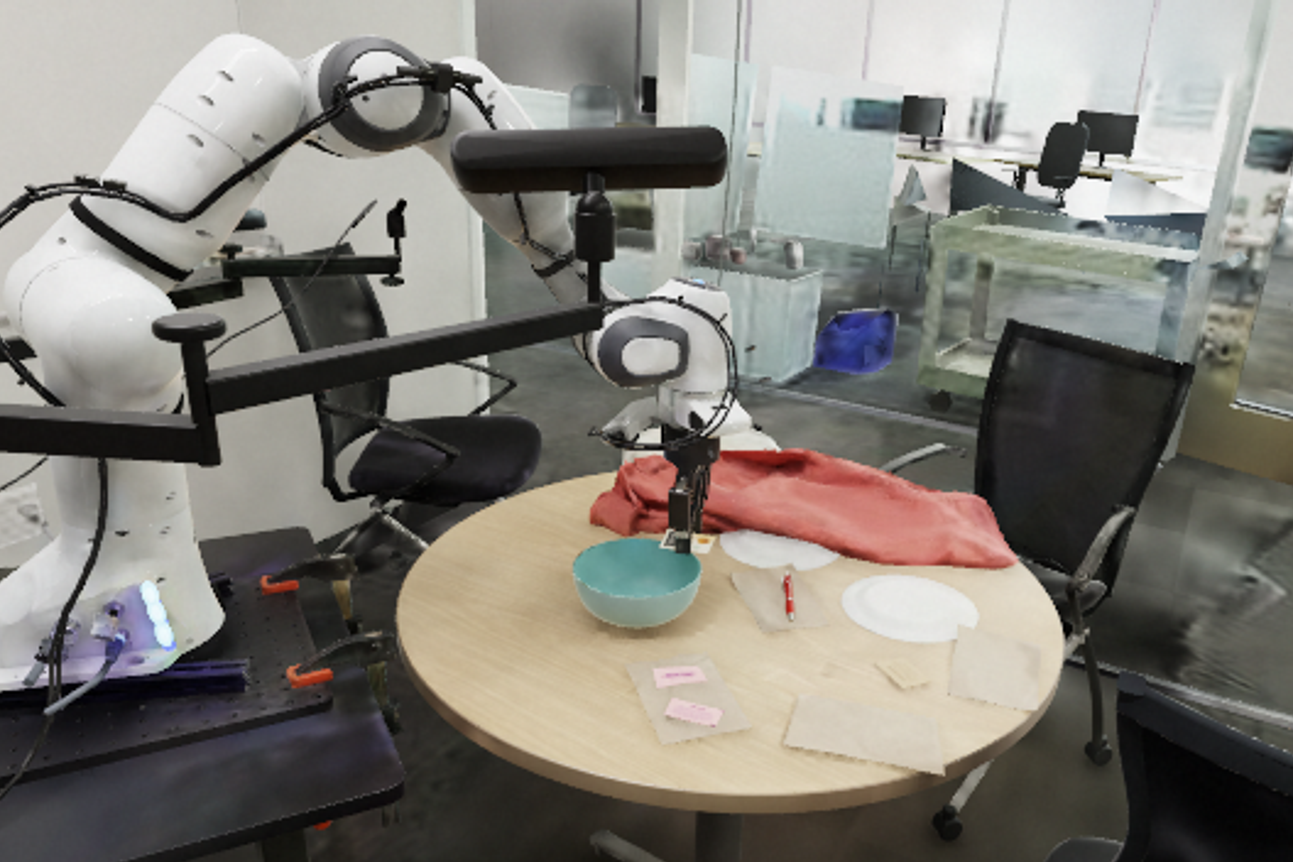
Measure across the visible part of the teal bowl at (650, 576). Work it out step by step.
Actual span ≈ 15.9 cm
Edge pixels: (575, 582), (700, 582)
Span in pixels = 700 - 575 = 125 px
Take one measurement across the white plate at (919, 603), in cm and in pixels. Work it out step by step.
Actual span ≈ 19.0 cm
Edge pixels: (842, 601), (979, 616)
Span in pixels = √((979 - 842)² + (616 - 601)²) = 138 px
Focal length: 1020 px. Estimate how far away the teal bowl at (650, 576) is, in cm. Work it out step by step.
Depth = focal length · actual span / span in pixels = 1020 · 15.9 / 125 = 129.7 cm
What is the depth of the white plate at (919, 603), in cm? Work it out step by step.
Depth = focal length · actual span / span in pixels = 1020 · 19.0 / 138 = 140.4 cm
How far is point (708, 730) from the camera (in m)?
1.141
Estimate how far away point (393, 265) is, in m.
1.506
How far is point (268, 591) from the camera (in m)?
1.210
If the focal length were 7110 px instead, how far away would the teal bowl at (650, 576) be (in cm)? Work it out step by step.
Depth = focal length · actual span / span in pixels = 7110 · 15.9 / 125 = 904.4 cm
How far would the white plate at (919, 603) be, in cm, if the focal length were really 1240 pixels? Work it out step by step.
Depth = focal length · actual span / span in pixels = 1240 · 19.0 / 138 = 170.7 cm
